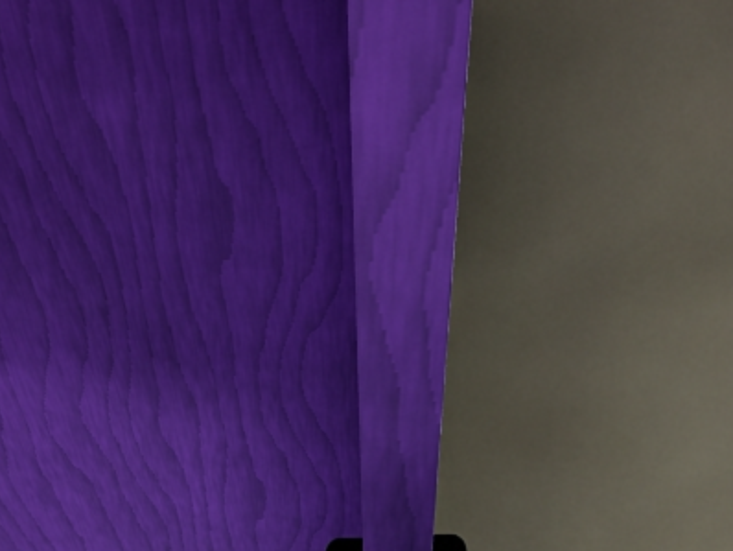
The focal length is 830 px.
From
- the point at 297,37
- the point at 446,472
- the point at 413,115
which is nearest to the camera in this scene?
the point at 413,115

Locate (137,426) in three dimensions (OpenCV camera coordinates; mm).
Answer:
(-40, 26, 144)

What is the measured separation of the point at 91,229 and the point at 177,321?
0.76 inches

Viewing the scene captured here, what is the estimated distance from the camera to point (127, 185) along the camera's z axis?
112 mm

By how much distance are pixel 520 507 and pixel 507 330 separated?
54mm

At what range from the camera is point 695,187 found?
132 millimetres

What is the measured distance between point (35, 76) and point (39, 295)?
0.037 m

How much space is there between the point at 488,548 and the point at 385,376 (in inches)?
5.27

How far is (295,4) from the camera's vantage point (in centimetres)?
9.5

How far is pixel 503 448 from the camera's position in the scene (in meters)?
0.172

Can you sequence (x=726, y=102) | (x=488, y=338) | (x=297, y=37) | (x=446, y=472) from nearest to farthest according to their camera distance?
(x=297, y=37), (x=726, y=102), (x=488, y=338), (x=446, y=472)

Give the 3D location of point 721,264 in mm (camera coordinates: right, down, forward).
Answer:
(61, -2, 141)

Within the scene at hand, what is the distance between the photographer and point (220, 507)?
158 mm

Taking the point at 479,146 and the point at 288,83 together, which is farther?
the point at 479,146

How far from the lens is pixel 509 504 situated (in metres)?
0.184

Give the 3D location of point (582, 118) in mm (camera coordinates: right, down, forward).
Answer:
(32, -23, 125)

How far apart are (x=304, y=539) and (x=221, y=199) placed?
3.18 inches

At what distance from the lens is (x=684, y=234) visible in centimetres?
13.8

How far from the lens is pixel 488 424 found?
168 mm

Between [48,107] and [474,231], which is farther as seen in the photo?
[474,231]

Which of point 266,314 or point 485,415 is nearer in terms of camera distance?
point 266,314

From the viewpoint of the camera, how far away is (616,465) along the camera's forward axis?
0.574 ft

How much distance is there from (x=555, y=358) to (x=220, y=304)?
0.066 metres
